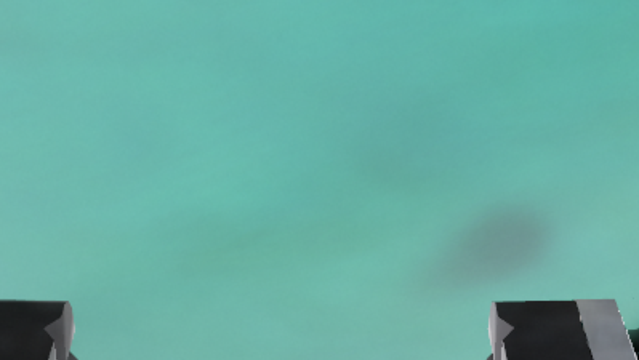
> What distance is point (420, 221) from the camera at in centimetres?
35.7 cm or so.
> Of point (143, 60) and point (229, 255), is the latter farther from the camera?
Yep
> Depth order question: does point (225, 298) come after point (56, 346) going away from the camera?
Yep
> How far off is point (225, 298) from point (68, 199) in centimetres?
Estimated: 6.7 cm.
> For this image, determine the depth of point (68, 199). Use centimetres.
Estimated at 32.1 cm.
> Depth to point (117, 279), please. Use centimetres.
About 35.4 cm.
